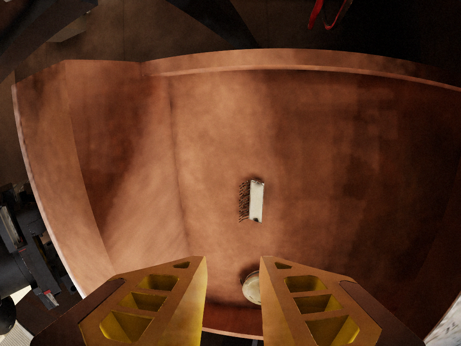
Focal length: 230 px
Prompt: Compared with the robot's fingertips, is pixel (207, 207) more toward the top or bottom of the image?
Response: Top.

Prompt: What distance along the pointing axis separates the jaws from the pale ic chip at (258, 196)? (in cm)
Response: 7.1 centimetres.

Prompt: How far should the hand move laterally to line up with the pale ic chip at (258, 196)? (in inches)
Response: Right 0.6 inches.

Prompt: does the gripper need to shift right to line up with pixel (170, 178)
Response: No.

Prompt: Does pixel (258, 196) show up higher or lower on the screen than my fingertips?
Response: Higher.

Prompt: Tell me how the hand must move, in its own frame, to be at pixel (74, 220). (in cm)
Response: Left 7.6 centimetres; up 1.3 centimetres; forward 0.6 centimetres.

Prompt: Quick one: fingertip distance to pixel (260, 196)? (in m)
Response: 0.073 metres.

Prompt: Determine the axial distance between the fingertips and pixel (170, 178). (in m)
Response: 0.076 metres.

